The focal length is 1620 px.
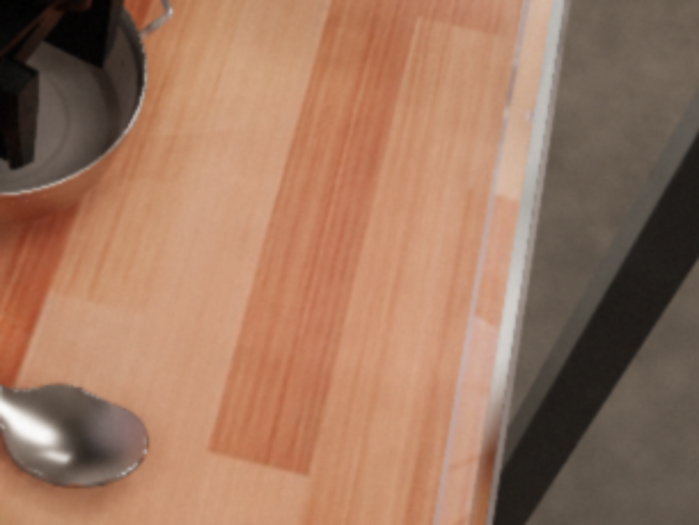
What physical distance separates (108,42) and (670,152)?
1.551 feet

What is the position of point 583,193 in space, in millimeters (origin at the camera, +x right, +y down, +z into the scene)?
(245, -72, 1709)

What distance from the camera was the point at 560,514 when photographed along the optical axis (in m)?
1.508

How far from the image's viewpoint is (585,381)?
1112 mm

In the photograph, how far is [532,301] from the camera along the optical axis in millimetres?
1627

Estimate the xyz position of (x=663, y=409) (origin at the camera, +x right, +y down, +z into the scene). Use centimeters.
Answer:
(30.4, 14.2, 158.6)

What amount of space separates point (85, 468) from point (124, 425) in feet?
0.060

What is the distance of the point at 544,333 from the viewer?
1.609 m

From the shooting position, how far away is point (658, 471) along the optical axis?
5.083ft

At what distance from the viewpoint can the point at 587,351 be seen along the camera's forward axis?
1.080 metres

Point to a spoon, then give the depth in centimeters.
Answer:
[92,429], 50.2 centimeters

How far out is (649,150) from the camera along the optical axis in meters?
1.754

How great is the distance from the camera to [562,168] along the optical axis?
1.722 meters
